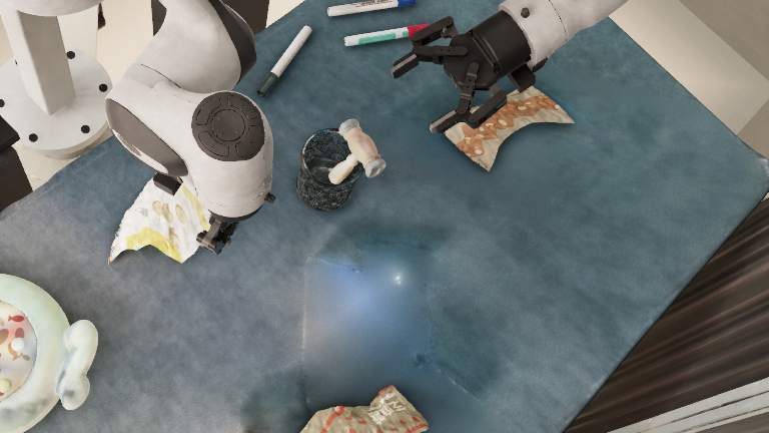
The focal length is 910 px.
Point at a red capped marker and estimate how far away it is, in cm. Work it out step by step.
Pixel: (364, 37)
Edge pixels: (344, 41), (408, 31)
Size in pixels = √((408 - 344)² + (41 - 31)²) = 65 px
Physical size ≈ 10.4 cm
Distance from the camera = focal length · physical size / size in pixels = 910 · 10.4 / 65 = 145.6 cm
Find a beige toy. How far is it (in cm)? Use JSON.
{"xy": [364, 144], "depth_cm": 120.5}
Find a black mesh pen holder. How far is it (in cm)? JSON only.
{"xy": [331, 197], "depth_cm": 126.5}
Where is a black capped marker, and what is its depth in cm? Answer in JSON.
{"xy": [305, 31], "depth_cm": 139.4}
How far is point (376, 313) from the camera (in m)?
1.271
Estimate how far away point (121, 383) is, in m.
1.172
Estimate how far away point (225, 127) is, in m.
0.872
